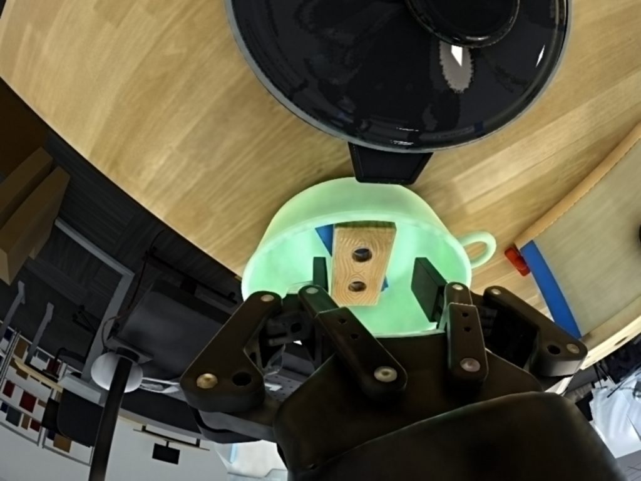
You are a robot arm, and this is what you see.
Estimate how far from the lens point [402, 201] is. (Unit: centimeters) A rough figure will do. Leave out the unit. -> 15
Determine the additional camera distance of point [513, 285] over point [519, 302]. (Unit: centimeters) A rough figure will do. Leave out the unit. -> 17
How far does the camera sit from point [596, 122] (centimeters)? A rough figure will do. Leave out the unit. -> 13
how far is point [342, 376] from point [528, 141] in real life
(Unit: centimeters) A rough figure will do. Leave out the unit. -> 19
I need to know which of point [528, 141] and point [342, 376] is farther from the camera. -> point [528, 141]
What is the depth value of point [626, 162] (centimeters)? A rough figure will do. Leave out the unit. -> 13
